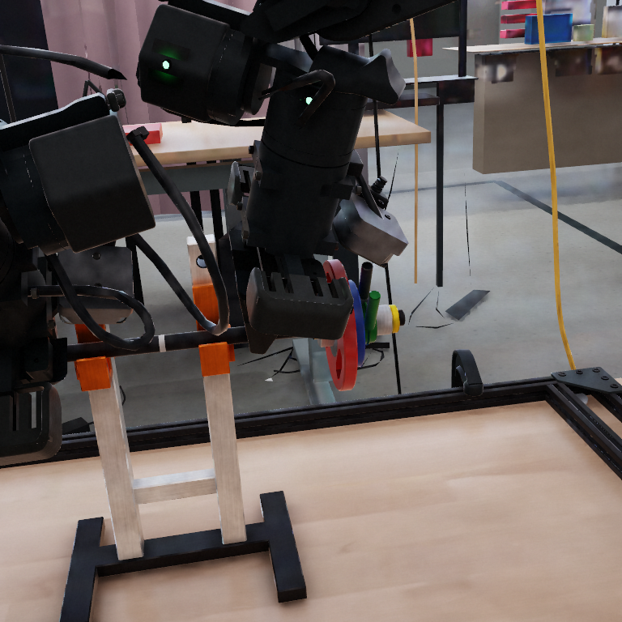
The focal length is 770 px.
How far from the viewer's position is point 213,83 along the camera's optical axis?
443mm

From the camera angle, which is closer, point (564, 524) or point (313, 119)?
point (313, 119)

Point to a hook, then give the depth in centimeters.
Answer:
[91, 371], 53.3 centimeters

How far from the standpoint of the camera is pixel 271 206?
474 mm

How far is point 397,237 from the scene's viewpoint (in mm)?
507

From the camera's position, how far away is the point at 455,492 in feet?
2.31

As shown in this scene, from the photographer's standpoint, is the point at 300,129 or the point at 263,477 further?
the point at 263,477

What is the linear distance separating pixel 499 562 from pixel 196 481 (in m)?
0.25

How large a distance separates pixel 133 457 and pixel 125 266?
0.39 m

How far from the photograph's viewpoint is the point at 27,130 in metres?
0.36

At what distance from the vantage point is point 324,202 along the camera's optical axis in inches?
18.70

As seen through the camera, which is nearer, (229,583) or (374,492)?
(229,583)

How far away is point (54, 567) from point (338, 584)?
9.30 inches

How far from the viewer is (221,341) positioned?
1.800 feet

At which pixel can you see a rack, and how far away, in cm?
(108, 560), 62.1 cm

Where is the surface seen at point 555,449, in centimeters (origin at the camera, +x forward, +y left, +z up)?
(76.1, -24.2, -13.7)

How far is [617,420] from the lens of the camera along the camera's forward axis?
807mm

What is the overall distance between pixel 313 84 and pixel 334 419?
466mm

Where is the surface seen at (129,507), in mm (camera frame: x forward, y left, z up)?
(606, 142, -154)
